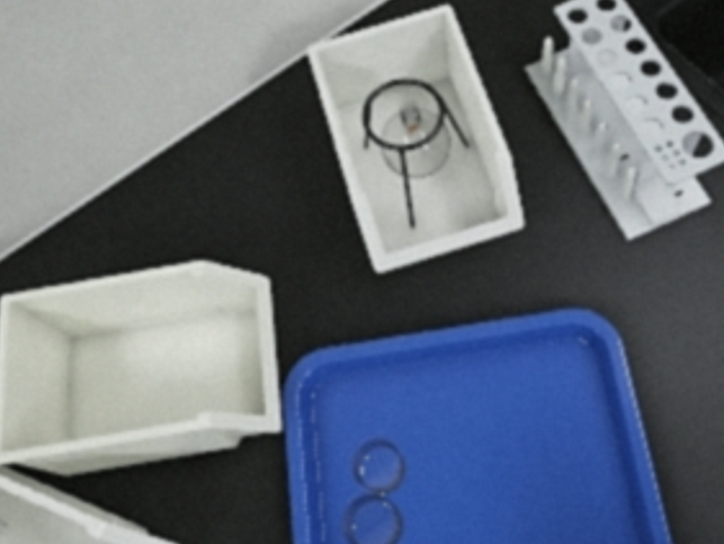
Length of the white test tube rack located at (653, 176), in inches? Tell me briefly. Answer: around 10.3 in
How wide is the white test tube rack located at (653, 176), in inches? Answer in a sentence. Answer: I'd put it at 5.4 in.
